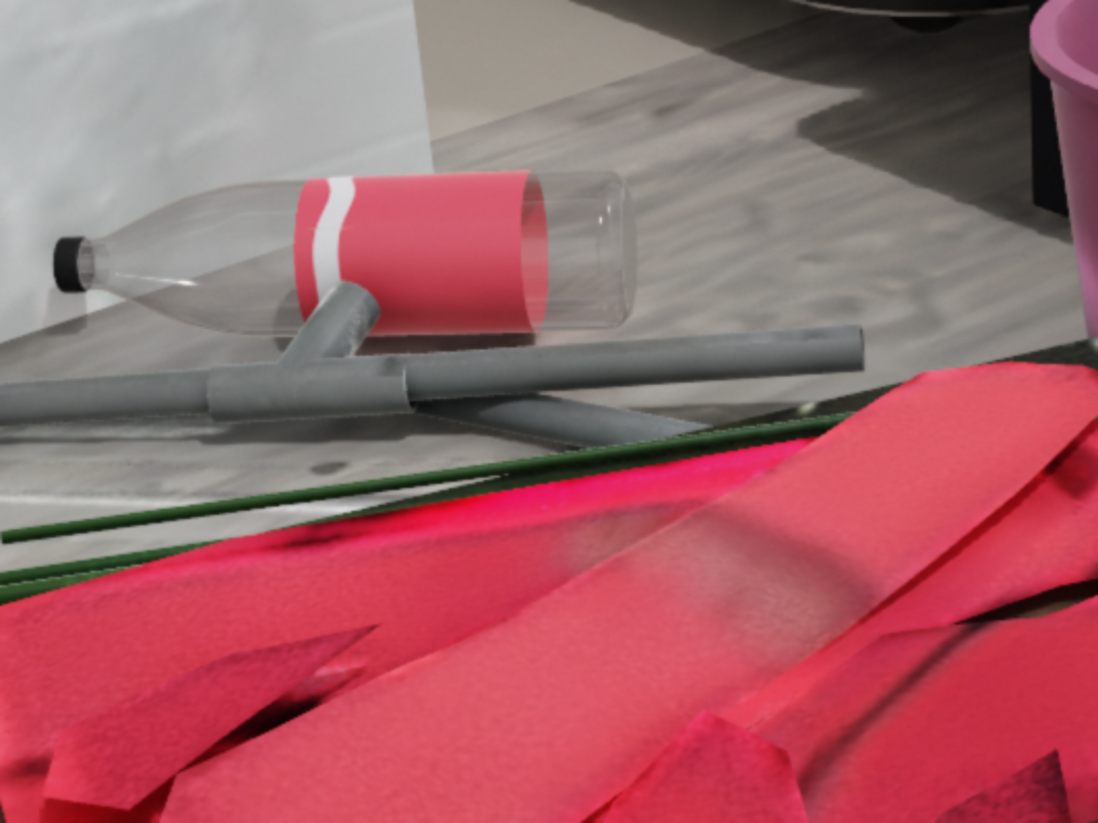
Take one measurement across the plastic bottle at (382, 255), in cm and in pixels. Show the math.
True size ≈ 30.5 cm
Opposite edges: (76, 264), (636, 248)
Size in pixels = √((636 - 76)² + (264 - 248)²) = 560 px
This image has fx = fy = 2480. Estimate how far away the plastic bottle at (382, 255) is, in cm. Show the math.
Depth = focal length × true size / size in pixels = 2480 × 30.5 / 560 = 135.1 cm
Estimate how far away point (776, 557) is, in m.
0.611
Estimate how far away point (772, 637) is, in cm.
58.4
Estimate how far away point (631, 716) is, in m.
0.561
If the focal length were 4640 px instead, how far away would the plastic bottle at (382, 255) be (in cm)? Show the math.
Depth = focal length × true size / size in pixels = 4640 × 30.5 / 560 = 252.7 cm
